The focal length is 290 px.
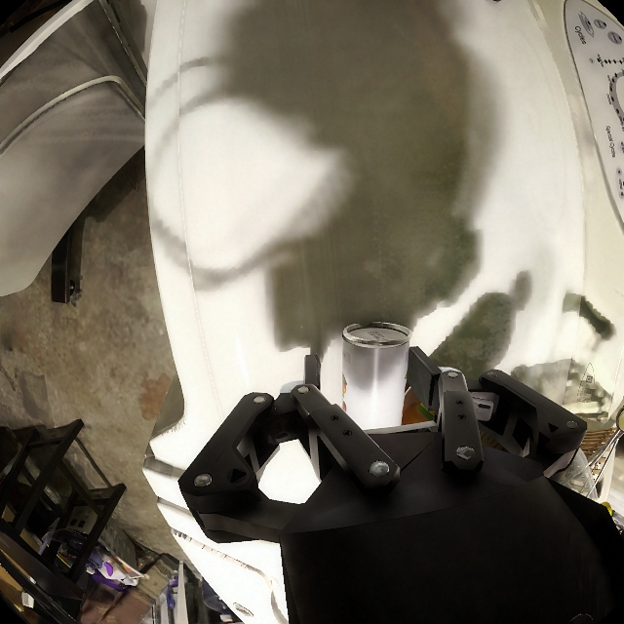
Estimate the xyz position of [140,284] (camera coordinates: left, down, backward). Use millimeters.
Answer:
(632, -103, -947)

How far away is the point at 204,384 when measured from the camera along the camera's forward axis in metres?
0.196

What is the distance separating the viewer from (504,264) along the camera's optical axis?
0.210 meters

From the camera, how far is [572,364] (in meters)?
0.287

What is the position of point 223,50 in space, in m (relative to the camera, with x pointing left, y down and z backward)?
(0.053, -0.158, -0.120)

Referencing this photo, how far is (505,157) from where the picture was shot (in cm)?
18.9

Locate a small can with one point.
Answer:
[388, 351]

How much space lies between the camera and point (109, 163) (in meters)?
0.407

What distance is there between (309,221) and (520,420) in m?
0.147

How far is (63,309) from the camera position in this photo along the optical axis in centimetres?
87.1

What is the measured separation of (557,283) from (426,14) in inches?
11.78

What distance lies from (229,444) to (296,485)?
0.149 m

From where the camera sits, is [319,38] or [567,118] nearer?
[319,38]

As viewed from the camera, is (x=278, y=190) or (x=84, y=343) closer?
(x=278, y=190)

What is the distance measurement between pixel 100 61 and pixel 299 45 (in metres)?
0.318

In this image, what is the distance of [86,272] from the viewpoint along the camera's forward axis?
873 mm

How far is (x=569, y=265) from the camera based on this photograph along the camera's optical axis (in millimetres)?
244

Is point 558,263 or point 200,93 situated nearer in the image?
point 200,93
